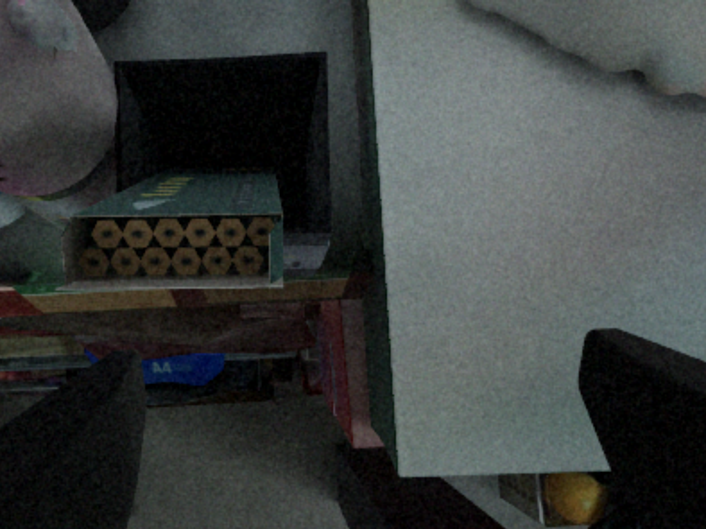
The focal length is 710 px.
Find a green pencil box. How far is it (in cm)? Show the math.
Location: (169, 242)
Endpoints: (64, 229), (282, 227)
Size in pixels = sqrt((282 - 64)^2 + (229 - 227)^2) = 218 px
Actual size: about 5.0 cm
Depth = focal length * actual size / size in pixels = 710 * 5.0 / 218 = 16.3 cm
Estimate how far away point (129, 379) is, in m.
0.10
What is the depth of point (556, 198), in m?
0.29
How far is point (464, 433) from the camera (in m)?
0.29
